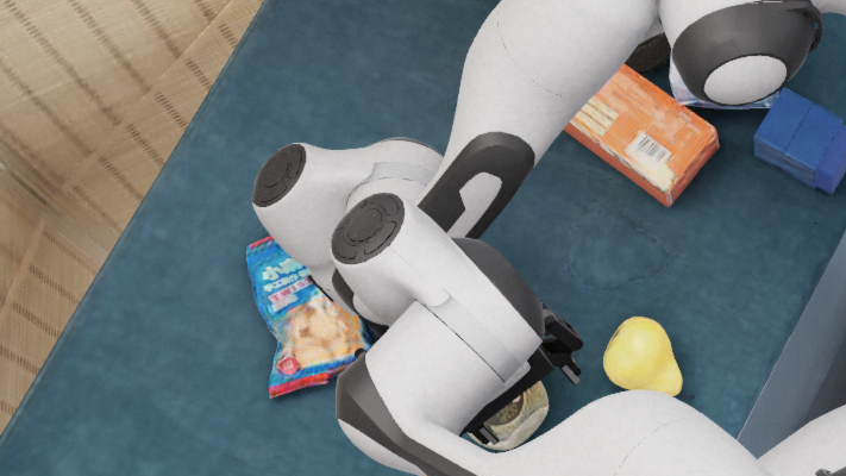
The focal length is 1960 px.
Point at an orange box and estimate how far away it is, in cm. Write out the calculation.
Location: (680, 146)
Endpoints: (617, 169), (672, 96)
Span in the image = √((672 - 617)² + (169 - 96)²) = 91 px
Real span ≈ 9.7 cm
Depth = focal length · real span / span in the image = 1960 · 9.7 / 91 = 208.9 cm
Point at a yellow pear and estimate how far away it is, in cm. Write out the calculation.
Location: (638, 345)
Endpoints: (611, 380), (672, 353)
Span in the image = √((672 - 611)² + (380 - 353)²) = 67 px
Real span ≈ 6.9 cm
Depth = focal length · real span / span in the image = 1960 · 6.9 / 67 = 201.9 cm
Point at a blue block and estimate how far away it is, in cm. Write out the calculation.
Location: (787, 108)
Endpoints: (765, 161), (794, 92)
Span in the image = √((794 - 765)² + (161 - 92)²) = 75 px
Real span ≈ 8.3 cm
Depth = focal length · real span / span in the image = 1960 · 8.3 / 75 = 216.9 cm
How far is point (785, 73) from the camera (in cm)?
155.9
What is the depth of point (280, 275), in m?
2.086
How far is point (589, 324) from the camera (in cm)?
208.0
